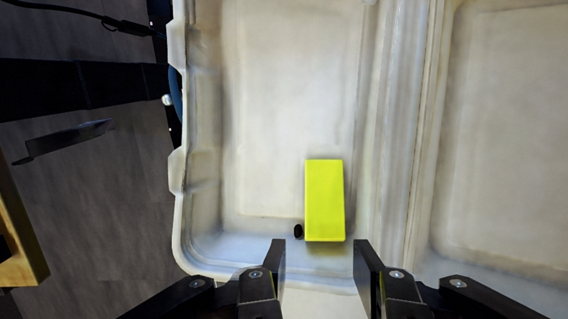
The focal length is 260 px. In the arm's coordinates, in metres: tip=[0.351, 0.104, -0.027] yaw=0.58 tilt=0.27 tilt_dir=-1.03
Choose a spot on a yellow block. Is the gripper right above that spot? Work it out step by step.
Yellow block: at (328, 196)
Spot straight below the gripper: (317, 208)
Offset right in the picture ≈ 0.008 m
Offset up in the picture ≈ 0.008 m
Picture right, in the arm's axes = (cos(yaw), sin(yaw)) = (cos(0.58), sin(0.58)) = (0.836, 0.548)
Picture up, in the arm's axes = (-sin(yaw), cos(yaw)) = (-0.548, 0.836)
Move = offset right * picture right + offset up * picture up = 0.008 * (0.836, 0.548) + 0.008 * (-0.548, 0.836) = (0.002, 0.011) m
Target = tip + move = (0.351, 0.104) + (0.002, 0.011) = (0.353, 0.115) m
Distance to move = sqrt(0.002^2 + 0.011^2) = 0.011 m
Lined up (within 0.02 m)? 0.011 < 0.02, so yes
